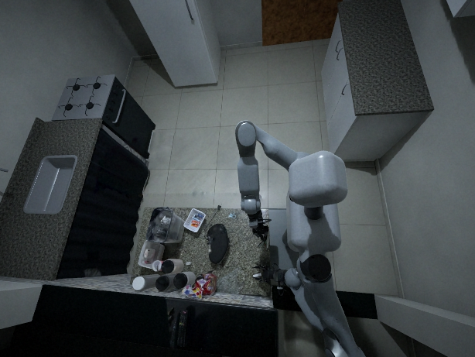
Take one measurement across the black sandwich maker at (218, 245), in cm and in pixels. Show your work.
True size ~ 25.2 cm
Endpoints: (216, 223), (220, 261)
Size in the image = sqrt((220 - 216)**2 + (261 - 223)**2) = 38 px
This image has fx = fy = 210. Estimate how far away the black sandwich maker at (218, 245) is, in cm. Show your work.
Distance = focal length * true size / size in the image = 210 * 25.2 / 38 = 139.3 cm
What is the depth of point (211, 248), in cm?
145.8
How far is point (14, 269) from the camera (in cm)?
157.6
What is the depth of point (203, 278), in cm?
130.7
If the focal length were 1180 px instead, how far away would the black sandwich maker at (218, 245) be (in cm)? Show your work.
Distance = focal length * true size / size in the image = 1180 * 25.2 / 38 = 782.5 cm
